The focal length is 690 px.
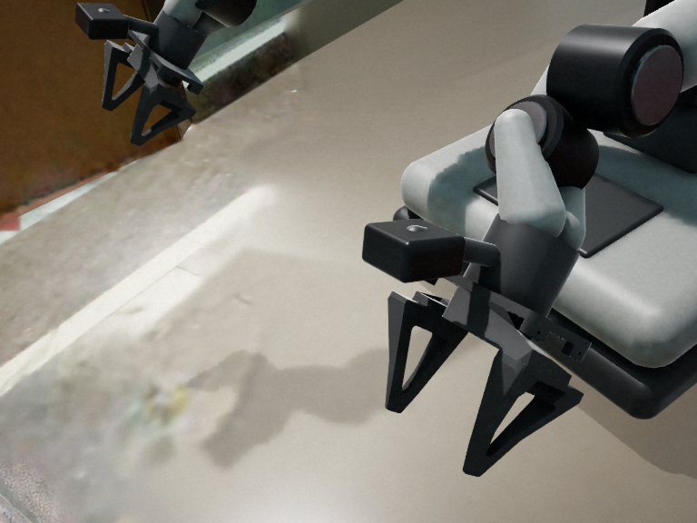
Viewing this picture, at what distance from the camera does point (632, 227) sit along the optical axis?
2.834ft

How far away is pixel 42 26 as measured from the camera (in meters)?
1.255

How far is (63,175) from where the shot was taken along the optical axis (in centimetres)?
140.6

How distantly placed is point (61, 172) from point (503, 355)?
48.79 inches

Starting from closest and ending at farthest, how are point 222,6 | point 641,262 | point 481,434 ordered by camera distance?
point 481,434 < point 222,6 < point 641,262

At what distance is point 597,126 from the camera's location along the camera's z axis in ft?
1.398

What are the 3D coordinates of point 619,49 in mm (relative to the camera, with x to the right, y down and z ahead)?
(155, -121, 397)

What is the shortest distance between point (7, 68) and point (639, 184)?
1078 millimetres

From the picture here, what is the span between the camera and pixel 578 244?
0.428 m

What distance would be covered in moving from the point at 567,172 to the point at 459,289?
0.102m

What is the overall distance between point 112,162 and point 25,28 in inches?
12.62

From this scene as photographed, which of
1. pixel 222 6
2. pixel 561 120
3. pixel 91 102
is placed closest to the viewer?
pixel 561 120

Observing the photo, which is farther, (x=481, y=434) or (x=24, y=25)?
(x=24, y=25)

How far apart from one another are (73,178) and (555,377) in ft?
4.140

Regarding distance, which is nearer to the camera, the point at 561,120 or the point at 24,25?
the point at 561,120

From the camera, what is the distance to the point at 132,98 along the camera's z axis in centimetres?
143.8

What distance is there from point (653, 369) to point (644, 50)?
1.678 feet

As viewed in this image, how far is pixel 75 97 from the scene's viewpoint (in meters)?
1.354

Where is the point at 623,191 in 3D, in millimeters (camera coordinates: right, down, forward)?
(365, -93, 920)

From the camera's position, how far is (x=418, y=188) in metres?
1.013

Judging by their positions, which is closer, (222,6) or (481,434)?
(481,434)

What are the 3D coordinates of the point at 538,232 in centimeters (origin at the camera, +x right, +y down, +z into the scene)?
(11.1, -1.7, 40.6)

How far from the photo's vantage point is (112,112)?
1.420 metres
